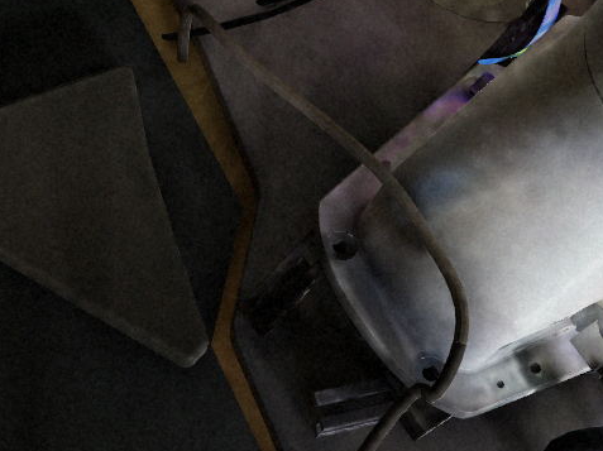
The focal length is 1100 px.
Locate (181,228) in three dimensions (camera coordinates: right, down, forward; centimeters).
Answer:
(-6.7, 0.1, 61.7)

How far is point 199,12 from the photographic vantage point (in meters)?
0.577

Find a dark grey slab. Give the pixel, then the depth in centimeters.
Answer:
(111,235), 58.9 centimeters

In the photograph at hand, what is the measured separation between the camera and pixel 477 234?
20.64 inches

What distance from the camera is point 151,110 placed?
2.112 feet

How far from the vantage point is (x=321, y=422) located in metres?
0.557

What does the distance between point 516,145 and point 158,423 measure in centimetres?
22.9

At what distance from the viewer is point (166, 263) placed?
58.9cm

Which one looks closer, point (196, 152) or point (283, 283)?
point (283, 283)

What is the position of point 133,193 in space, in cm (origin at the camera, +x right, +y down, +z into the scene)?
(-9.2, -1.7, 60.2)

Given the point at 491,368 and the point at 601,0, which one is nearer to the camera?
the point at 601,0

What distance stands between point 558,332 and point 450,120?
0.129 metres

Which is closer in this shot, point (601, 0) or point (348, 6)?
point (601, 0)

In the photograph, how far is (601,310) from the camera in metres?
0.542

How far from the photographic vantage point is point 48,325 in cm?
57.9

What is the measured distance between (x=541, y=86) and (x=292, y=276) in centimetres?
16.4

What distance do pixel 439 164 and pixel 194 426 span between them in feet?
0.607

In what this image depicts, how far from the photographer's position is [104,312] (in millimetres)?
572
